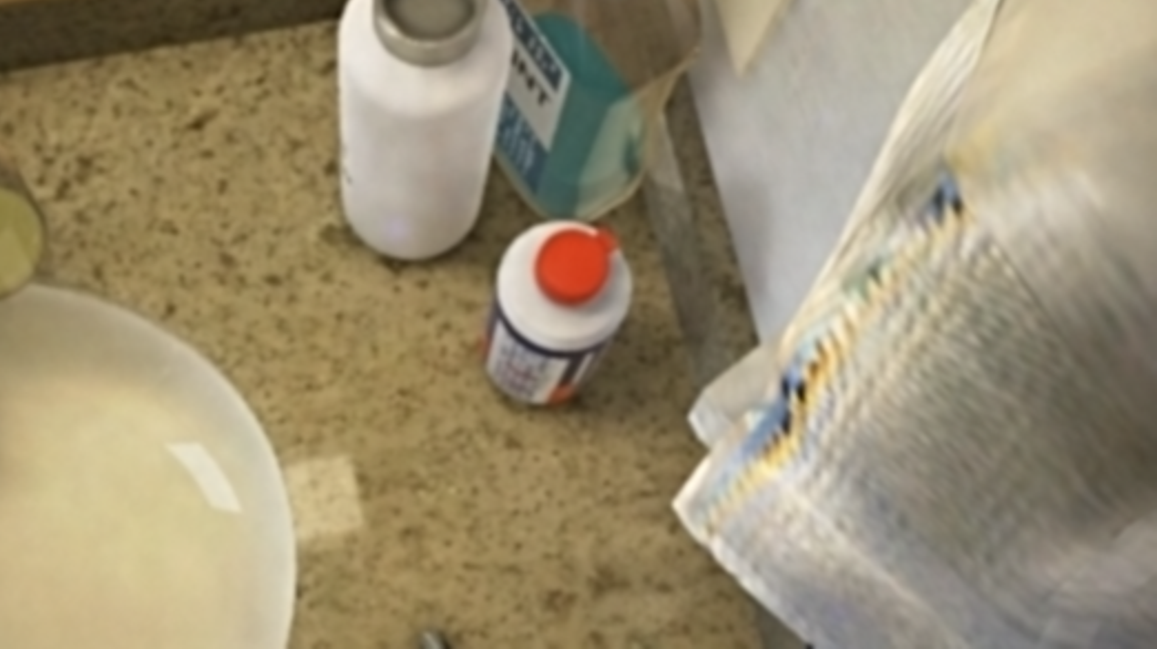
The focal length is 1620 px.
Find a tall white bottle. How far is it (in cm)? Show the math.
Pixel: (426, 100)
Edge pixels: (341, 101), (500, 101)
Apparent span = 500 − 341 = 159 px
Real span ≈ 7.4 cm
Distance from the camera = focal length × real span ÷ apparent span = 1620 × 7.4 ÷ 159 = 75.4 cm
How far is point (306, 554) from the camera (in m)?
0.846
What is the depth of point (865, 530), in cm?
45.4
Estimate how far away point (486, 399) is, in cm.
87.9
